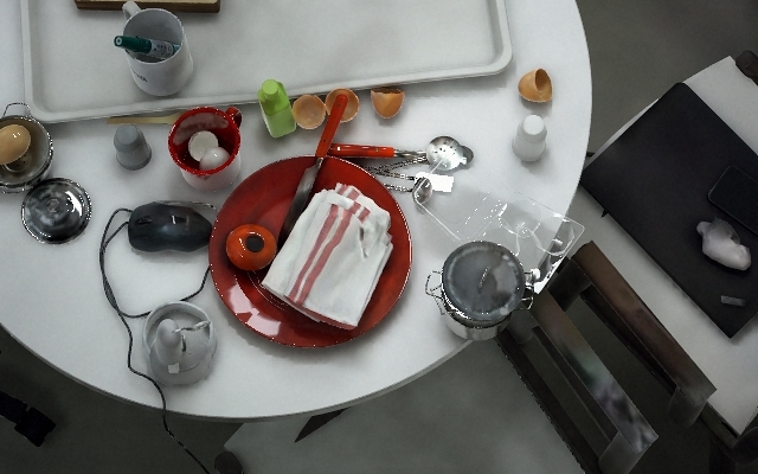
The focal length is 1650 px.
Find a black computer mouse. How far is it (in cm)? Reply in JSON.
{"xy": [175, 226], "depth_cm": 208.9}
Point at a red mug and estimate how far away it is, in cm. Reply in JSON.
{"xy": [184, 134], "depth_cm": 212.9}
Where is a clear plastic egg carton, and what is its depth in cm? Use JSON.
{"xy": [468, 177], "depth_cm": 212.6}
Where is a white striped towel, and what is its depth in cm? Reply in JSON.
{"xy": [320, 275], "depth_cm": 202.8}
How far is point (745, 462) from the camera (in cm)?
237.7
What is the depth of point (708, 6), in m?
3.041
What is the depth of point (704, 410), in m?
2.401
